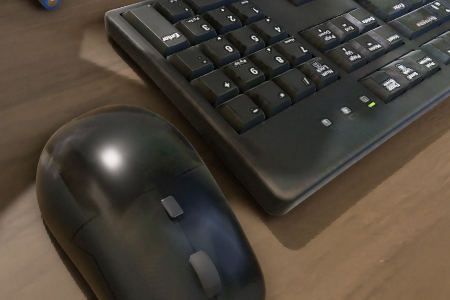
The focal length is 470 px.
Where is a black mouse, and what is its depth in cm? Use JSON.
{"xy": [127, 220], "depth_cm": 15.2}
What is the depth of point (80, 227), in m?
0.157
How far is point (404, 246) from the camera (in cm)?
20.8
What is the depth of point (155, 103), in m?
0.234
